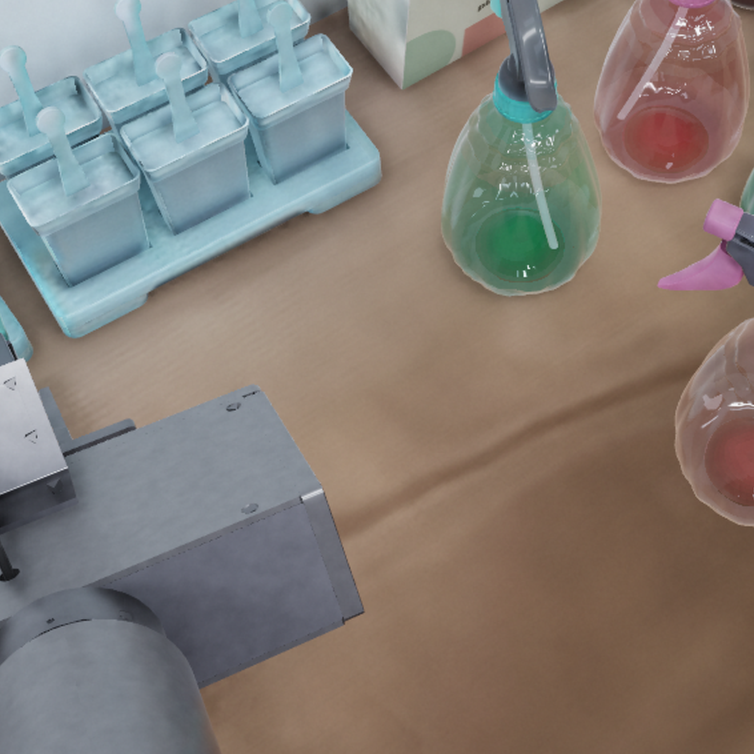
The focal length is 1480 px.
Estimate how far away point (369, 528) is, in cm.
74.6
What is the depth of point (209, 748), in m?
0.321
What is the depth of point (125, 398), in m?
0.782
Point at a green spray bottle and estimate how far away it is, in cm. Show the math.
Position in the image: (521, 172)
Opposite edges: (443, 193), (602, 196)
Span in pixels = sqrt((602 - 443)**2 + (196 - 193)**2) = 159 px
Physical span ~ 8.4 cm
Depth = focal length * physical span / span in pixels = 1480 * 8.4 / 159 = 78.2 cm
